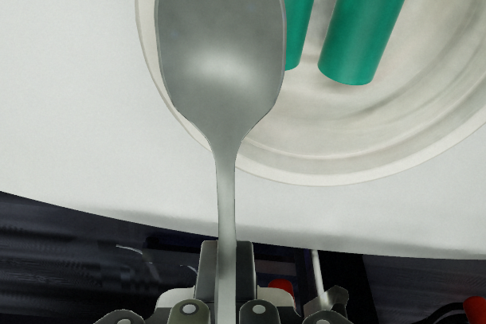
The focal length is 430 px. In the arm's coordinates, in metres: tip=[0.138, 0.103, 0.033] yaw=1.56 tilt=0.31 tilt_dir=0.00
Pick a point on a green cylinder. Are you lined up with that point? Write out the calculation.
Green cylinder: pixel (355, 53)
Spot straight below the gripper: (231, 111)
Error right in the picture ≈ 0.056 m
Error up in the picture ≈ 0.051 m
Picture right, in the arm's axes = (cos(yaw), sin(yaw)) = (cos(1.56), sin(1.56)) = (0.011, 1.000)
Picture up, in the arm's axes = (-sin(yaw), cos(yaw)) = (-1.000, 0.011)
Move = error right × picture right + error up × picture up = 0.056 × (0.011, 1.000) + 0.051 × (-1.000, 0.011) = (-0.050, 0.057) m
New position = tip + move = (0.138, 0.103) + (-0.050, 0.057) = (0.088, 0.160) m
Length of the move = √((-0.050)² + 0.057²) = 0.076 m
Lined up (within 0.02 m)? 0.076 ≥ 0.02, so no
